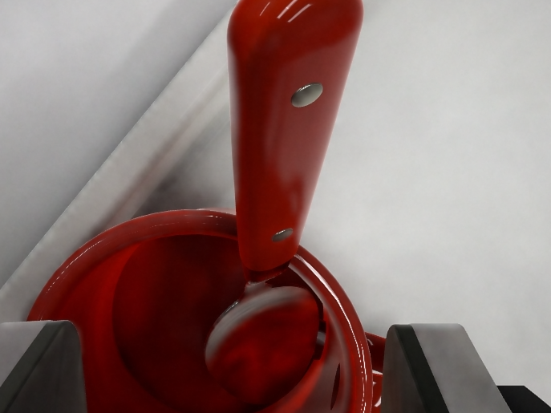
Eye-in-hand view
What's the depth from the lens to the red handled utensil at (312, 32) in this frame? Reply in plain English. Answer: The depth is 3.2 in.
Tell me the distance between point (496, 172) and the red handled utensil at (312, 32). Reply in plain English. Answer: Looks like 7.0 in.
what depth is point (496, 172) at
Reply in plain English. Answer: Estimated at 9.5 in.
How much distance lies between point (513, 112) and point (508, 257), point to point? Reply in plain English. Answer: They're about 2.1 in apart.
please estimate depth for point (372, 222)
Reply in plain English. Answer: Maybe 9.5 in.
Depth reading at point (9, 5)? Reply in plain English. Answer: Roughly 9.4 in from the viewpoint.
